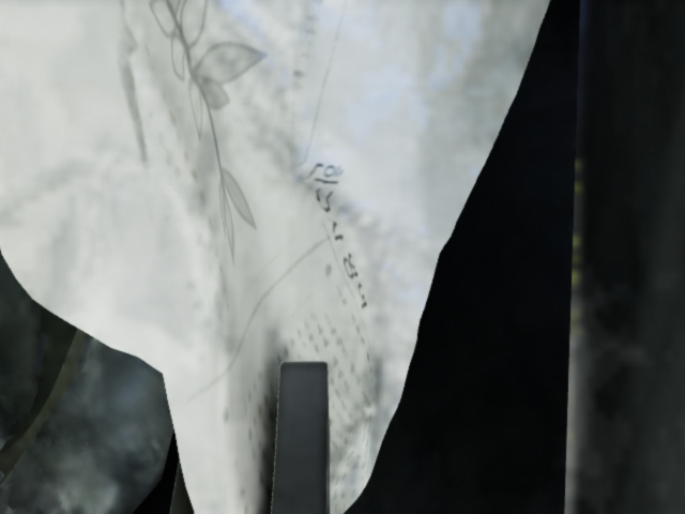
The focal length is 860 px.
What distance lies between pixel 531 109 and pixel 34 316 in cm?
27.3

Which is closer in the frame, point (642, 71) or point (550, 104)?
point (642, 71)

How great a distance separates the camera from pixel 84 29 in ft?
0.320

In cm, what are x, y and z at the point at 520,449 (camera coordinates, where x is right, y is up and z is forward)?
(7.4, -8.0, 36.1)

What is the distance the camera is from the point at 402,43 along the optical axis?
0.143 meters

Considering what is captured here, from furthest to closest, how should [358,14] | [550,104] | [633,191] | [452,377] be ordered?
[550,104]
[452,377]
[633,191]
[358,14]

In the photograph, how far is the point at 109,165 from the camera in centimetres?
9.7

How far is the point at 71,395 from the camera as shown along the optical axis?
311 millimetres

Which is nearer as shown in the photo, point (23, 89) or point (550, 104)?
point (23, 89)

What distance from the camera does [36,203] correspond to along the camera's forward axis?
87 mm

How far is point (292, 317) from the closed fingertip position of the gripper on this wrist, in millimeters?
19

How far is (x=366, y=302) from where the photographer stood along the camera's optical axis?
0.577 feet

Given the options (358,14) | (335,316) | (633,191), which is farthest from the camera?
(633,191)

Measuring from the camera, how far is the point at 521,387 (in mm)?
375

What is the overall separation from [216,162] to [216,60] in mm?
19

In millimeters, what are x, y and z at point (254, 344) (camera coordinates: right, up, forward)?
(-13, -13, 127)

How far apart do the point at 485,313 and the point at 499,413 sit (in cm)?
4.9

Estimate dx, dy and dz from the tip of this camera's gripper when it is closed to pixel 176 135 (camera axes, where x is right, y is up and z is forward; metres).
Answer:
(-0.008, 0.037, -0.028)

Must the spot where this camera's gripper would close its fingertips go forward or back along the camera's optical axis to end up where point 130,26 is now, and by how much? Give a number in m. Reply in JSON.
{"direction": "back", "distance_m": 0.029}

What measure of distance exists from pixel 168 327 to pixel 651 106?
227 mm

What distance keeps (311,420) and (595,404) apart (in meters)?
0.233

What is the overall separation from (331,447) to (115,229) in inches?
2.46

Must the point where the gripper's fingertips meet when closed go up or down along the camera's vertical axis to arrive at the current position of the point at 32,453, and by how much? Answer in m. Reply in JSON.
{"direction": "down", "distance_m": 0.044}

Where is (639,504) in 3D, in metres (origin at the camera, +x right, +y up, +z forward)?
(0.082, -0.069, 0.240)

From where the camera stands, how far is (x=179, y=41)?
0.124 meters

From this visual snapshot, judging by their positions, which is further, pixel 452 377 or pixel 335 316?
pixel 452 377

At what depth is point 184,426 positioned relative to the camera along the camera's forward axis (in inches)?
3.92
